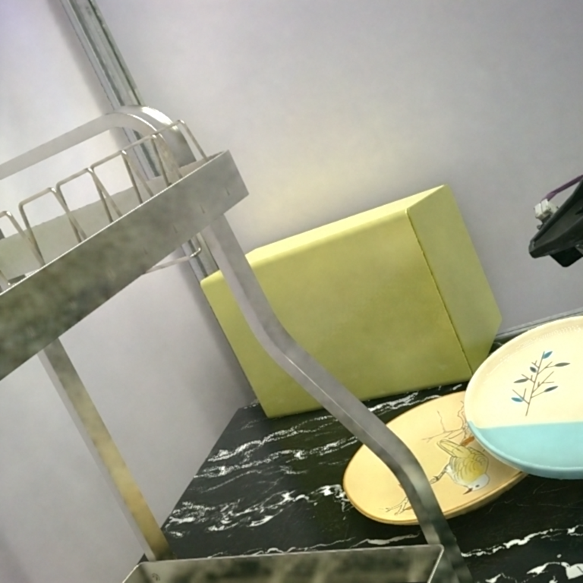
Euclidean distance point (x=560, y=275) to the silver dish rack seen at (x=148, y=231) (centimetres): 76
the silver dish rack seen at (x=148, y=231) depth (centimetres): 44
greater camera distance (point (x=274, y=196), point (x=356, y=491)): point (x=274, y=196)
